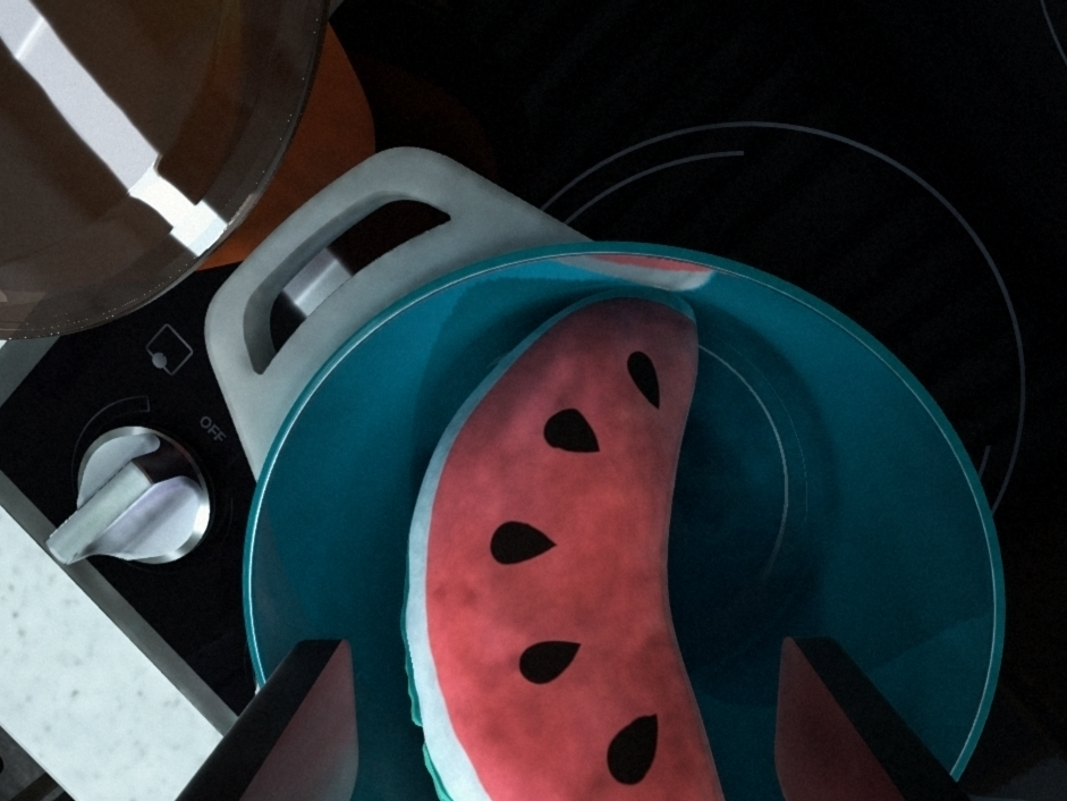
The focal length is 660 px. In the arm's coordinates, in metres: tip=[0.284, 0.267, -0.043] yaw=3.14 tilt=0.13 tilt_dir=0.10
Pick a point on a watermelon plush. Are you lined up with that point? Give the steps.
Watermelon plush: at (514, 494)
Where the gripper would land: (579, 633)
Gap right in the image: about -0.013 m
Gap up in the image: about 0.019 m
Image right, in the arm's axes = (cos(yaw), sin(yaw)) = (cos(3.14), sin(3.14)) = (-1.000, 0.002)
Image up, in the arm's axes = (-sin(yaw), cos(yaw)) = (-0.002, -1.000)
Move = gap right * image right + gap up * image up = -0.013 * (-1.000, 0.002) + 0.019 * (-0.002, -1.000) = (0.013, -0.019) m
Target = tip + move = (0.284, 0.267) + (0.013, -0.019) = (0.297, 0.248) m
Distance to move = sqrt(0.013^2 + (-0.019)^2) = 0.023 m
Lined up (within 0.02 m)? 0.023 >= 0.02, so no
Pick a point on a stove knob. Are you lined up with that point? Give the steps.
Stove knob: at (168, 506)
Where the gripper would land: (579, 633)
Gap right in the image: about -0.123 m
Gap up in the image: about -0.004 m
Image right, in the arm's axes = (cos(yaw), sin(yaw)) = (cos(3.14), sin(3.14)) = (-1.000, 0.002)
Image up, in the arm's axes = (-sin(yaw), cos(yaw)) = (-0.002, -1.000)
Move = gap right * image right + gap up * image up = -0.123 * (-1.000, 0.002) + (-0.004) * (-0.002, -1.000) = (0.123, 0.004) m
Target = tip + move = (0.284, 0.267) + (0.123, 0.004) = (0.407, 0.271) m
Distance to move = sqrt(0.123^2 + 0.004^2) = 0.123 m
Lined up (within 0.02 m)? 0.123 >= 0.02, so no
